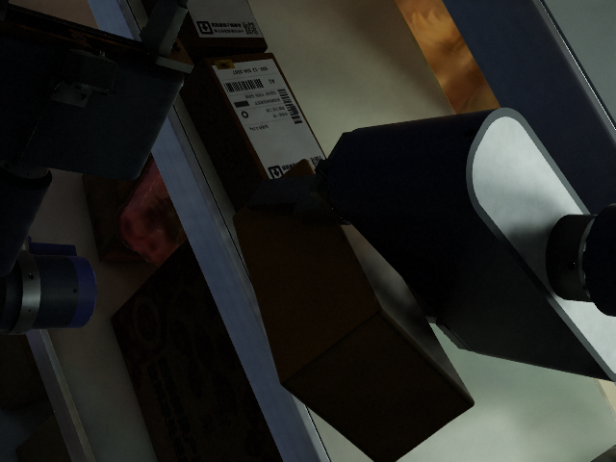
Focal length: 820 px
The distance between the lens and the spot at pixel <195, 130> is 77.4 cm.
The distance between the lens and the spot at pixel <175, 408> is 105.4 cm.
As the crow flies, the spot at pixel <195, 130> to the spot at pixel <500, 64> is 36.4 cm.
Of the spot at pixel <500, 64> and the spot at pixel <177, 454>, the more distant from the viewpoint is the spot at pixel <177, 454>.
